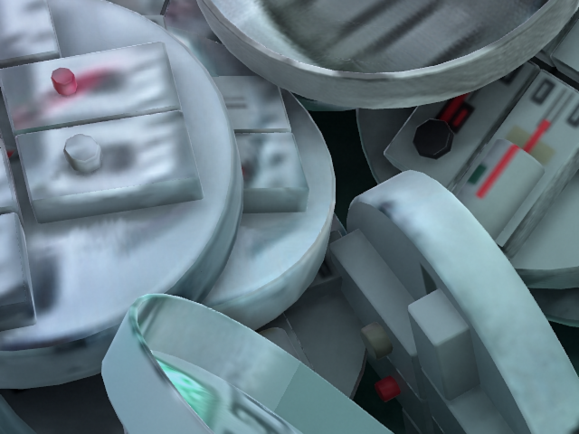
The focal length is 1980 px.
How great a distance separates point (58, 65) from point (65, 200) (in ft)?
0.133

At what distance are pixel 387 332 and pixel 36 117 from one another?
10.5 centimetres

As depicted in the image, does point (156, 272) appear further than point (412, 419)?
No

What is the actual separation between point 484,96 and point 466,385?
92 millimetres

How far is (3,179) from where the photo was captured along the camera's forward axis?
18.34 inches

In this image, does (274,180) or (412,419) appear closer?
(274,180)

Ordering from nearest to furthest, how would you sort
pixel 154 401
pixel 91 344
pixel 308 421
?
pixel 154 401 < pixel 91 344 < pixel 308 421

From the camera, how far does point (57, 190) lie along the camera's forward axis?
0.464 metres

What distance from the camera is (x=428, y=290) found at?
484 mm

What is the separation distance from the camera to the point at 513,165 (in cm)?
51.7

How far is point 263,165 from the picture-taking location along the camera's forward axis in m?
0.499

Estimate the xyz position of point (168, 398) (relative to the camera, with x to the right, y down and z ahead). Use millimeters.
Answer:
(-24, 35, 386)

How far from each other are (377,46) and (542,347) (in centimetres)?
10.1

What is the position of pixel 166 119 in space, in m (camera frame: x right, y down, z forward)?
(-0.030, -0.023, 0.475)

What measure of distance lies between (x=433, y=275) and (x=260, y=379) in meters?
0.049

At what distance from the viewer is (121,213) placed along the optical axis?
1.544 ft

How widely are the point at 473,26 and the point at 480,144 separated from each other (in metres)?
0.034

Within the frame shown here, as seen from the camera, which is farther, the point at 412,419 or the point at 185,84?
the point at 412,419

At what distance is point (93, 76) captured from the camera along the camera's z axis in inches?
19.03

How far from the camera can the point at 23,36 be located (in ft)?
1.612

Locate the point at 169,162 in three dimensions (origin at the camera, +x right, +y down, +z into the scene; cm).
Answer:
(-2.8, -1.3, 46.8)

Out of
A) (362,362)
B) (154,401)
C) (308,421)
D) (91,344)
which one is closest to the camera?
(154,401)

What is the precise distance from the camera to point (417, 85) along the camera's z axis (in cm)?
49.8
